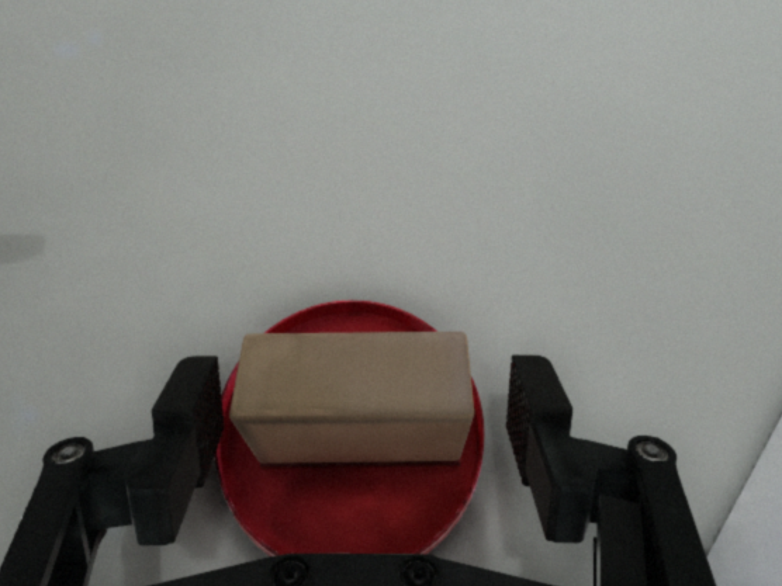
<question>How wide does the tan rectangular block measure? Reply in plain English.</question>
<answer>Looks like 45 mm.</answer>
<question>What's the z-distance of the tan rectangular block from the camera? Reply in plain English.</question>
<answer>Looks like 112 mm.</answer>
